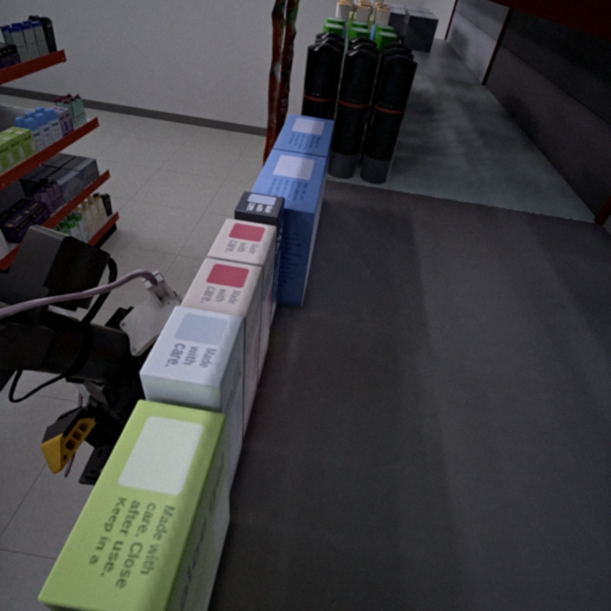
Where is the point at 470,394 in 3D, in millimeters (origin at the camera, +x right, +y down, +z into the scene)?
(144, 77, 355)

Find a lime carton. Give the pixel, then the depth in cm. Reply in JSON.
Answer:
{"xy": [129, 555], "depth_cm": 13.5}

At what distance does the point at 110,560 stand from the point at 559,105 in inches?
40.18

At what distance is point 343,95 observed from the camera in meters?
0.578

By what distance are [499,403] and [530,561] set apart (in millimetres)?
123

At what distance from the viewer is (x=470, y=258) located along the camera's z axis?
1.703 ft

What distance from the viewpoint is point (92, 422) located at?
1.624ft

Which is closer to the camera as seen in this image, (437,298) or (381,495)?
(381,495)

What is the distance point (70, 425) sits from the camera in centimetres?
47.4

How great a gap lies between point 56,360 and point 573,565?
428mm

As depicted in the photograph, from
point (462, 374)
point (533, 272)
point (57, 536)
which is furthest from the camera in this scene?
point (57, 536)

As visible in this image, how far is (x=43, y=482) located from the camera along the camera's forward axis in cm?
157.9

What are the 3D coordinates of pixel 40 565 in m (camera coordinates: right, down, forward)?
(-0.900, 0.883, 1.380)

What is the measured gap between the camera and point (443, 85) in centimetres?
122.1

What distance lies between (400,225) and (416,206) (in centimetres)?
7.2

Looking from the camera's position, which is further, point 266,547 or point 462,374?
point 462,374

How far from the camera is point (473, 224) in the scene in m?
0.588

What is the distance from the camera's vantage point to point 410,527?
10.51 inches
